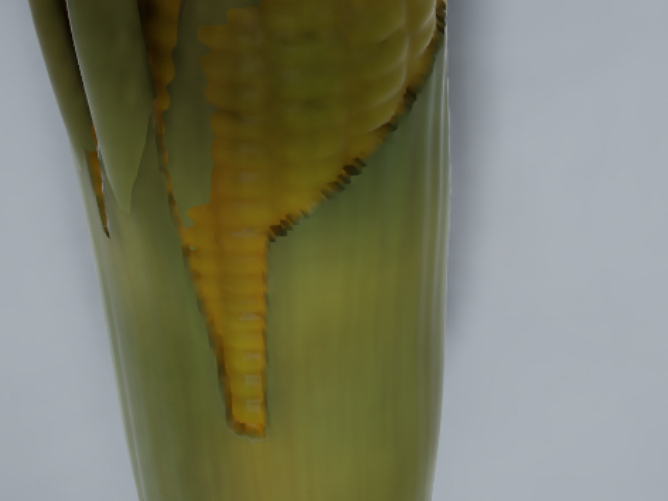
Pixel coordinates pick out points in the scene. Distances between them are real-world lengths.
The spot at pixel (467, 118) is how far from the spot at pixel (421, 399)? ~5.1 cm.
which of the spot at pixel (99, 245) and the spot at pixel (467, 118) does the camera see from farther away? The spot at pixel (467, 118).
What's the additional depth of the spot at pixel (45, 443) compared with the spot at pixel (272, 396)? ~7.1 cm.
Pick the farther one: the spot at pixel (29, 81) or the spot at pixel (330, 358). The spot at pixel (29, 81).
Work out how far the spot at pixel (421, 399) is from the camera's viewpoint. ~16.1 cm.
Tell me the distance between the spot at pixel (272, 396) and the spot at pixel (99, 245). ~2.7 cm.
